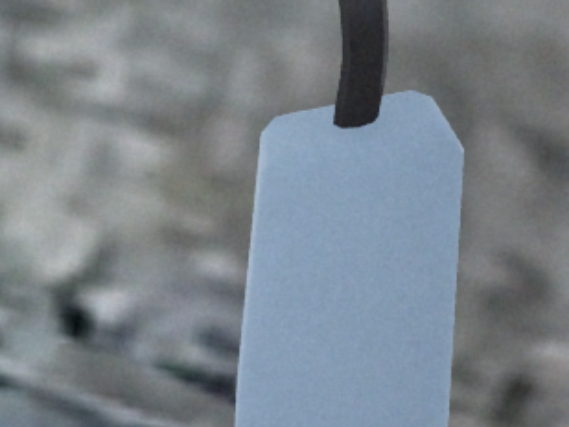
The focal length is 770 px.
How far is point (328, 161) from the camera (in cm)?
10.9
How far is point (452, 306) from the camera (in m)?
0.119
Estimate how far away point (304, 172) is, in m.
0.109
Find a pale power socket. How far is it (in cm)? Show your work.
Location: (385, 378)
Endpoints: (247, 273), (456, 285)
Apparent span = √((456 - 247)² + (285 - 273)²) = 209 px
Actual span ≈ 3.2 cm
Distance from the camera = focal length · actual span / apparent span = 770 · 3.2 / 209 = 11.8 cm
